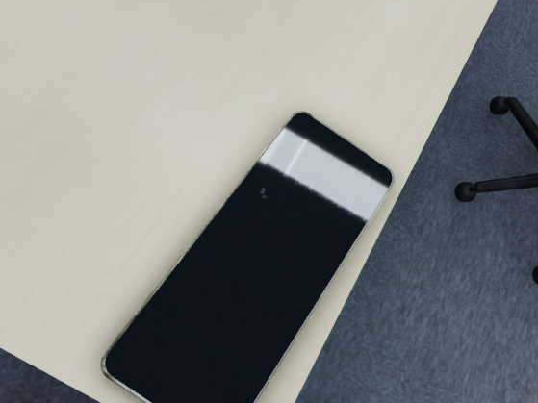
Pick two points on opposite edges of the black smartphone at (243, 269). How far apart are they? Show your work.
True span: about 6.9 cm
Endpoints: (195, 237), (311, 314)
Span in pixels = sqrt((311 - 195)^2 + (314 - 237)^2) = 139 px
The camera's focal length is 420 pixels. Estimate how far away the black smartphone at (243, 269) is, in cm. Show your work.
Distance = focal length * true span / span in pixels = 420 * 6.9 / 139 = 20.8 cm
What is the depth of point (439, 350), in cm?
98.3
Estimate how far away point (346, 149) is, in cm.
23.5
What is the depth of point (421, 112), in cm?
26.6
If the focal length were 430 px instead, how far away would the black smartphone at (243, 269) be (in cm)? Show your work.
Distance = focal length * true span / span in pixels = 430 * 6.9 / 139 = 21.3 cm
